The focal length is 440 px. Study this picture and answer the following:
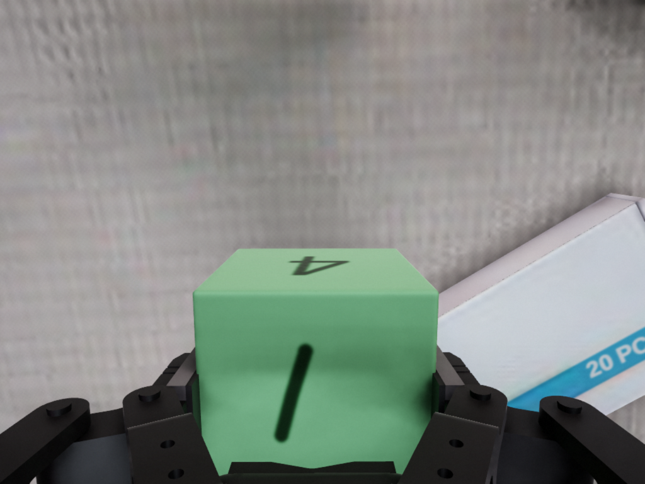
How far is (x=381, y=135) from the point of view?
0.222 metres

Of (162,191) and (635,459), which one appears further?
(162,191)

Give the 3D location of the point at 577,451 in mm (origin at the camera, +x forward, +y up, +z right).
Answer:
(88, -42, 51)

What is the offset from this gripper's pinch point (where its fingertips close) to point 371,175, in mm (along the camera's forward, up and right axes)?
(76, 76, 27)

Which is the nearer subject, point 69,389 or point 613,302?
point 613,302

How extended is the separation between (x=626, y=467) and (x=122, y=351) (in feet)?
0.771

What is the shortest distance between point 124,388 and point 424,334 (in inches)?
7.87

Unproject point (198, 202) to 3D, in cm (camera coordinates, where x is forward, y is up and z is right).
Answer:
(22.9, 2.0, -6.4)

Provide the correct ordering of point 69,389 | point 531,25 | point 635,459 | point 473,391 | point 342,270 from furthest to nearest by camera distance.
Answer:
point 69,389, point 531,25, point 342,270, point 473,391, point 635,459

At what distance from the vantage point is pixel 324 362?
120mm

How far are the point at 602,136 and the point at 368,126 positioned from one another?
0.117m

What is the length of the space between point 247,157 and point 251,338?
12.7 centimetres

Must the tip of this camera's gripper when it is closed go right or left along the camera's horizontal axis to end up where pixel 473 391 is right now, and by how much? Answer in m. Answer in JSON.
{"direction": "right", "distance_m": 0.038}

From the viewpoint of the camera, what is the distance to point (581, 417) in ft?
0.316

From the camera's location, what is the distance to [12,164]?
0.737ft

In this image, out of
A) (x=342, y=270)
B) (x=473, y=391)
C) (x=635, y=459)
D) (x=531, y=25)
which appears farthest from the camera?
(x=531, y=25)

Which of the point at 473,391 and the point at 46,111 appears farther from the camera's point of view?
the point at 46,111

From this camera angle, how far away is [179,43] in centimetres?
21.3

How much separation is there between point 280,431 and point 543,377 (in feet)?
0.517

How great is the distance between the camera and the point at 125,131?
22.1cm

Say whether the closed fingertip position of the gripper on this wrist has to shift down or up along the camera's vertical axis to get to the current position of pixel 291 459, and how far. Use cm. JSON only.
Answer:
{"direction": "down", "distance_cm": 1.9}

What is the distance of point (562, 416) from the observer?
0.097m

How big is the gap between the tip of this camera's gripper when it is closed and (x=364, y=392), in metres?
0.032

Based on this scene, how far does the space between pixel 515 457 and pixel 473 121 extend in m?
0.166

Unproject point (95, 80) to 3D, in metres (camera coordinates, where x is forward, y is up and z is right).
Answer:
(0.217, 0.078, -0.111)

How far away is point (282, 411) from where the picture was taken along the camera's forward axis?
0.122 m

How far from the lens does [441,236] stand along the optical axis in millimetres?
233
